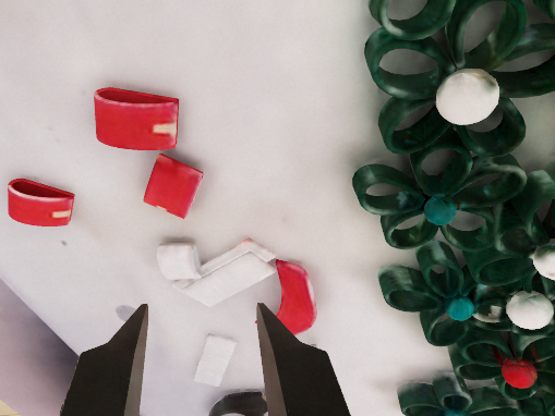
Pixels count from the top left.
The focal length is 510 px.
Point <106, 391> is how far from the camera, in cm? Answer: 10.0 centimetres.
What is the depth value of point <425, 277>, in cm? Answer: About 19.4 centimetres from the camera.
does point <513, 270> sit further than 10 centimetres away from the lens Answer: yes
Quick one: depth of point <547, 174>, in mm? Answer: It's 163 millimetres away.
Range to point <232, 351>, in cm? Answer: It's roughly 25.1 centimetres from the lens.
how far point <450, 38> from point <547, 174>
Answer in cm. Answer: Around 5.5 centimetres.
